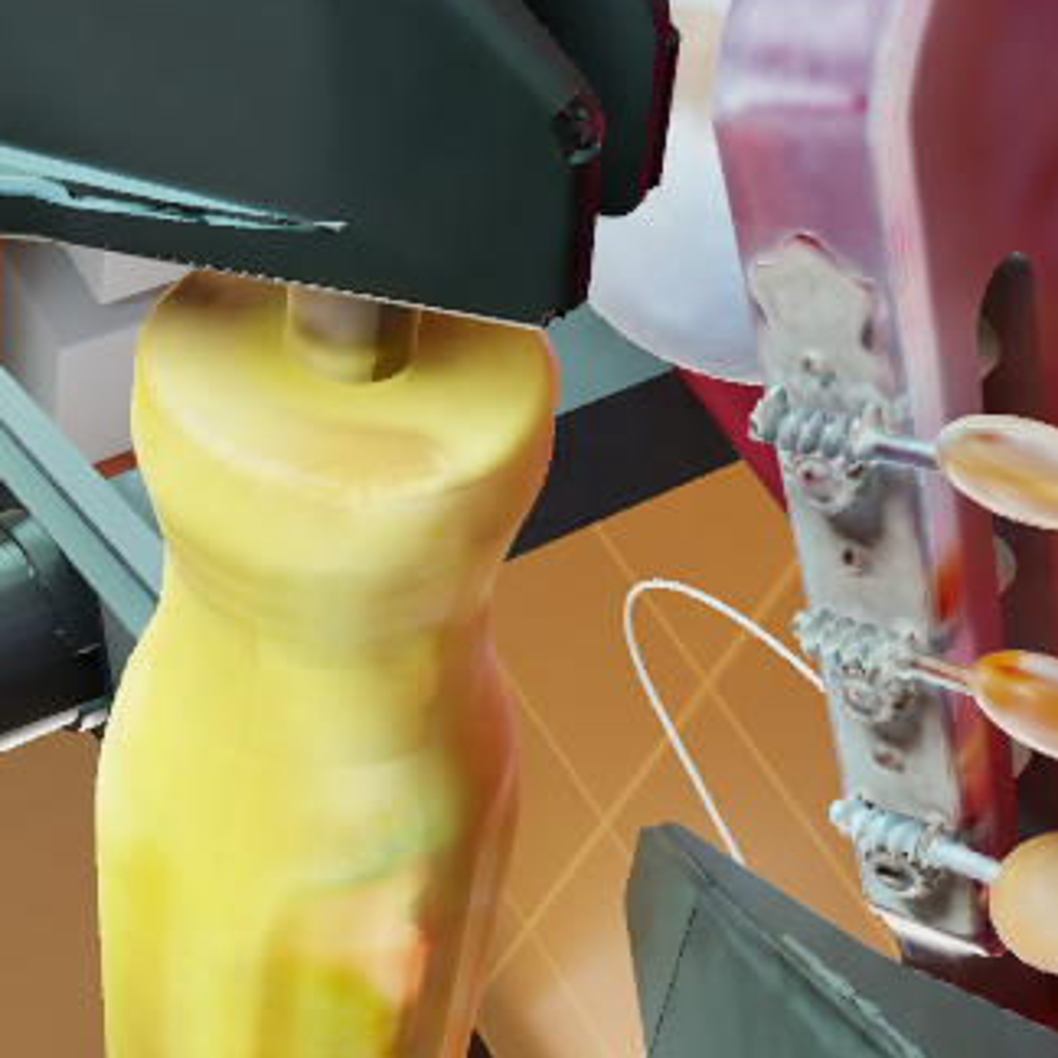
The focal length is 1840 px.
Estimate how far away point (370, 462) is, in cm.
10.1
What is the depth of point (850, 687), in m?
0.240
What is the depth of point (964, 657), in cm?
23.7
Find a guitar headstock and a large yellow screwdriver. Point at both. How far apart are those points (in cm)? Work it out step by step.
Guitar headstock: at (948, 151), depth ≈ 20.1 cm
Large yellow screwdriver: at (295, 494), depth ≈ 10.0 cm
Difference in the image plane ≈ 8.3 cm
Depth difference = 20.1 − 10.0 = 10.1 cm
Distance = √(difference in the image plane² + depth difference²) = √(8.3² + 10.1²) = 13.1 cm
